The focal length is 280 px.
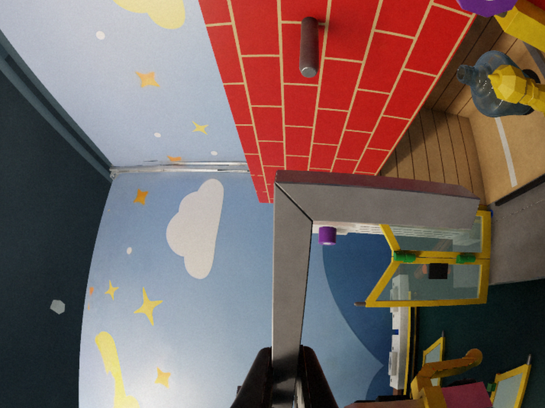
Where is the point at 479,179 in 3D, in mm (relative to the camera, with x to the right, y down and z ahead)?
(275, -41, 309)

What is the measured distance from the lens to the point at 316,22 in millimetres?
112

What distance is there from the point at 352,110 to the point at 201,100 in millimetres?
536

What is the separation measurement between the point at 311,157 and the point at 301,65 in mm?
146

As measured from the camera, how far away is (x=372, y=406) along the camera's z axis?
9.5 cm

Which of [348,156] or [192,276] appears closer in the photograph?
[348,156]

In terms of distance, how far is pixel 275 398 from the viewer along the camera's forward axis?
8.3 cm

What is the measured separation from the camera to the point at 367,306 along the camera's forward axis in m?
0.283

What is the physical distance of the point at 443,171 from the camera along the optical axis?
315mm

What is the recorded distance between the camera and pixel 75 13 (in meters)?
0.366

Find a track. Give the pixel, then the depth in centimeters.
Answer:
[406, 387], 45.2 centimeters

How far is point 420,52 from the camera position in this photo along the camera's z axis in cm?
11.9

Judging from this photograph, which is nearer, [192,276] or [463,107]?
[463,107]

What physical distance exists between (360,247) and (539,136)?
609 mm

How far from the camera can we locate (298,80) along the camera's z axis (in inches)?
6.16

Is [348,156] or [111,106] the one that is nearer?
[348,156]

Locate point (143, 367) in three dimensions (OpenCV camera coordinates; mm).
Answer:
(-373, 448, 649)

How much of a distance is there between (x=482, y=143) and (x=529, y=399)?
1.087 ft

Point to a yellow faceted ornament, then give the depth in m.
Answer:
(514, 85), 0.123 m
